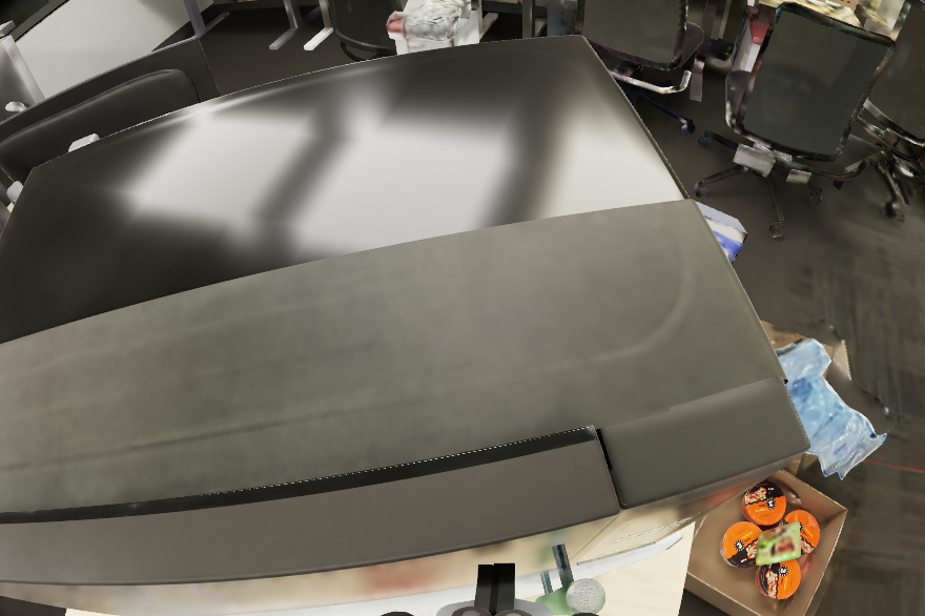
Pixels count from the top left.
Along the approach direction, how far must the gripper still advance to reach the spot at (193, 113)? About 10.5 cm
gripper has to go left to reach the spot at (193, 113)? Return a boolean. True
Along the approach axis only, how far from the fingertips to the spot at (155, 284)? About 3.4 cm
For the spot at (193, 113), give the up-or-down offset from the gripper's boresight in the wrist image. Up: 23.6 cm
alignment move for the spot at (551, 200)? Right: 2.4 cm, then up: 15.2 cm
